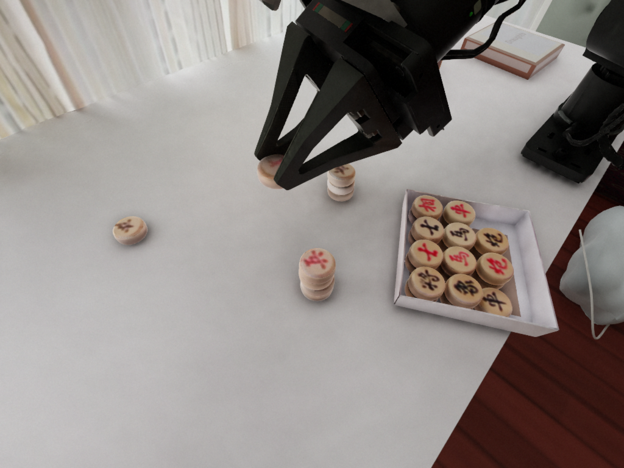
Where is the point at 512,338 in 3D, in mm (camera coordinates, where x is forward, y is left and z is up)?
(975, -618, -321)

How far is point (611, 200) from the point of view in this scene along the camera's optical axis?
1342 mm

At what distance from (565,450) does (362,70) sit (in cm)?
110.1

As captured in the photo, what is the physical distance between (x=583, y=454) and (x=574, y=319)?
0.39 meters

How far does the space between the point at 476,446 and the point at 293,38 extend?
1000 millimetres

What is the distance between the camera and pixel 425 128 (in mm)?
177

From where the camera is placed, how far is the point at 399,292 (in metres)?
0.23

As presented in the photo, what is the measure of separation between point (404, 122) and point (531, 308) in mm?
185

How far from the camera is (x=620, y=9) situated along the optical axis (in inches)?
11.28

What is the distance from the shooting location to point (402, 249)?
263 mm

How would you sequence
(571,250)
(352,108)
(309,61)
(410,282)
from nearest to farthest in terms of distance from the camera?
(352,108), (309,61), (410,282), (571,250)

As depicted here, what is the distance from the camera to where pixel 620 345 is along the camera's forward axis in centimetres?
97.3

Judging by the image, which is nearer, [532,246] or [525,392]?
[532,246]

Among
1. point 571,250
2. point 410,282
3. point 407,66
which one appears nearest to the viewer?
point 407,66

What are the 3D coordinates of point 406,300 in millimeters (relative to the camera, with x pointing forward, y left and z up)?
(235, -70, -49)

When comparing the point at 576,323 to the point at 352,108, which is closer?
the point at 352,108

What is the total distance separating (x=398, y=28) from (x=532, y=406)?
1.07m

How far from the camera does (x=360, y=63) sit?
0.15 metres

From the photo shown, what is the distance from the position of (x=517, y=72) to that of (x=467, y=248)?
1.252 feet

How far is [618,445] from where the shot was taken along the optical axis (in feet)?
2.68

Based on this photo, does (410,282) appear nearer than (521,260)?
Yes

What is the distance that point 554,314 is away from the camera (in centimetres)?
22.7

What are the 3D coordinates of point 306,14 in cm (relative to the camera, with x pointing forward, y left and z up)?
(17.7, 0.3, 12.2)
